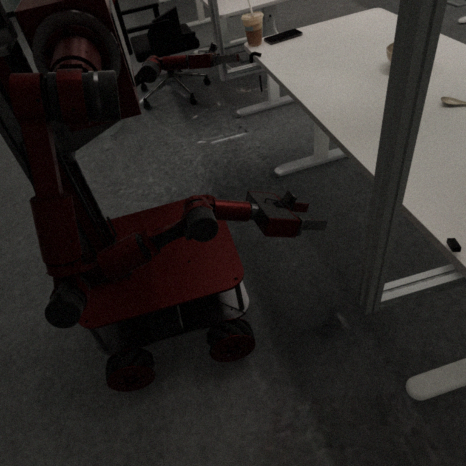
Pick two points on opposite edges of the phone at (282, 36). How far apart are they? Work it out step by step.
Actual size ≈ 17.2 cm
Edge pixels: (265, 42), (300, 31)
Apparent size = √((300 − 265)² + (42 − 31)²) = 37 px
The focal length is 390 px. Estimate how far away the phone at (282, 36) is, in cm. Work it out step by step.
Distance = focal length × actual size / apparent size = 390 × 17.2 / 37 = 181.3 cm
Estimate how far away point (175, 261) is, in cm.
145.6
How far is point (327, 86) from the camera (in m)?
1.434
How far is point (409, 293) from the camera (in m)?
0.804
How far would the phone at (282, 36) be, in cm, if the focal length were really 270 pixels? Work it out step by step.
Distance = focal length × actual size / apparent size = 270 × 17.2 / 37 = 125.5 cm
